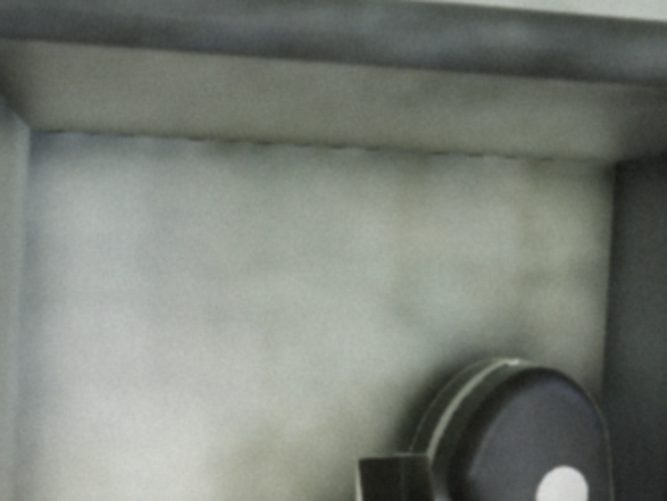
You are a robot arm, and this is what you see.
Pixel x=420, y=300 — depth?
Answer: 20.3 centimeters
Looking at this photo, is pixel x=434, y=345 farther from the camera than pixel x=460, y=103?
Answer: yes
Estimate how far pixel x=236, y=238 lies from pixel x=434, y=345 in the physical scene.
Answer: 3.1 centimeters
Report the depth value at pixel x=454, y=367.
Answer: 20.5 centimeters
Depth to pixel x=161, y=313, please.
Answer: 19.4 centimeters
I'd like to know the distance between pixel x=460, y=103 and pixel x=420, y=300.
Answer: 3.8 centimeters
